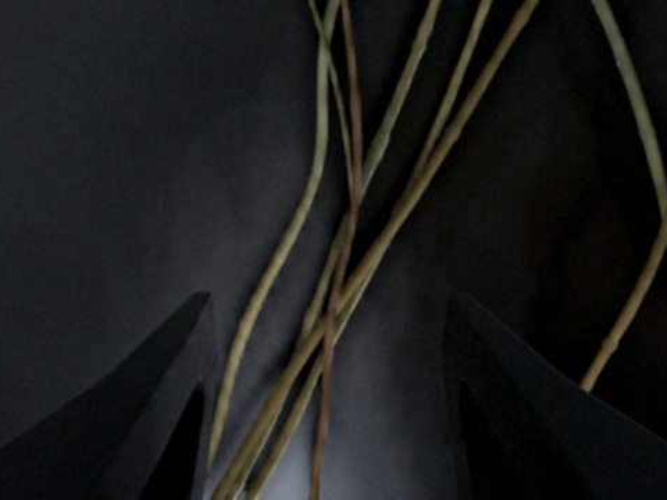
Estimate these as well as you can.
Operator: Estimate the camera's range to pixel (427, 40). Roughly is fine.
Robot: 23 centimetres.
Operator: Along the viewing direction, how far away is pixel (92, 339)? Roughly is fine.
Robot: 25 centimetres.
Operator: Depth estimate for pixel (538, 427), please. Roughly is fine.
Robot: 7 centimetres.
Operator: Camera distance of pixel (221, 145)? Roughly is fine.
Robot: 23 centimetres.
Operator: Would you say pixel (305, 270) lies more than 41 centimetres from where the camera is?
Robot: Nope.
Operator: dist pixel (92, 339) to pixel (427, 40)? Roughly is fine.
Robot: 16 centimetres.
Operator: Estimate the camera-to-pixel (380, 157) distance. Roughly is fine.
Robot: 23 centimetres.
